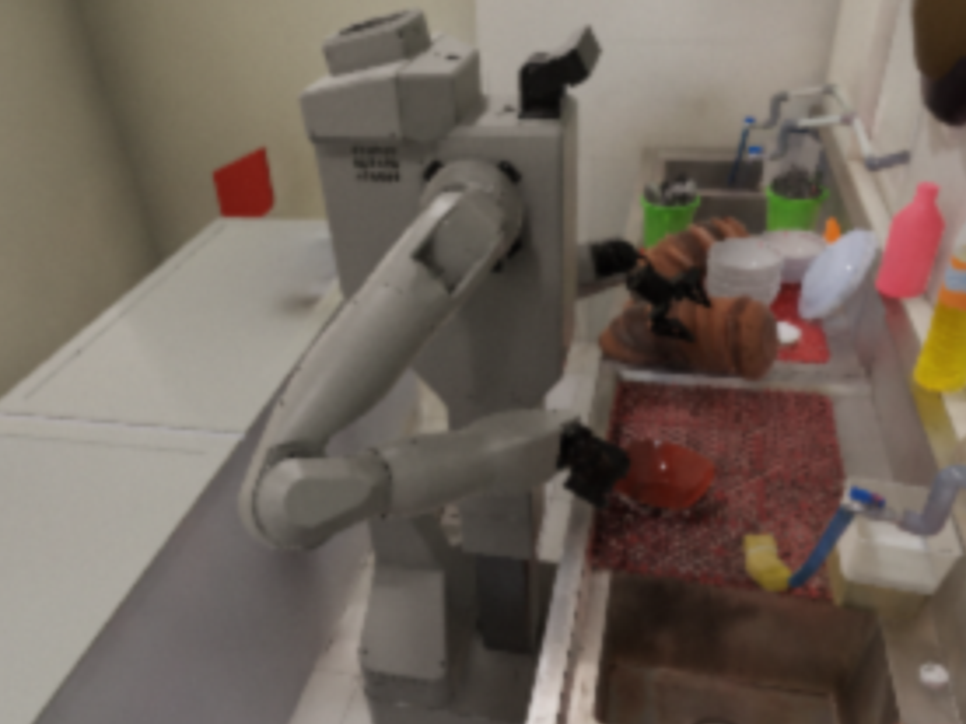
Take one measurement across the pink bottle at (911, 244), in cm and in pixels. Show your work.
Real size ≈ 22.4 cm
Opposite edges: (896, 296), (931, 181)
Size in pixels = sqrt((931 - 896)^2 + (296 - 181)^2) = 120 px
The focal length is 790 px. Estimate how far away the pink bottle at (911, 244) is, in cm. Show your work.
Distance = focal length * real size / size in pixels = 790 * 22.4 / 120 = 147.5 cm
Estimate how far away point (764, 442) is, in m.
1.548
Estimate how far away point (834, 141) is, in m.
2.424
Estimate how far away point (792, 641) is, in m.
1.328
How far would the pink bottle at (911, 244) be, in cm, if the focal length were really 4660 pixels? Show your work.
Distance = focal length * real size / size in pixels = 4660 * 22.4 / 120 = 869.9 cm
